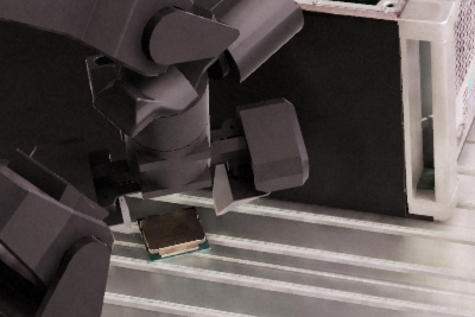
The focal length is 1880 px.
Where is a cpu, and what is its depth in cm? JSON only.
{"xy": [162, 241], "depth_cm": 137.5}
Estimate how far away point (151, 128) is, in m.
1.202
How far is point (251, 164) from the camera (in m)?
1.308
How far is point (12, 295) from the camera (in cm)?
119.2
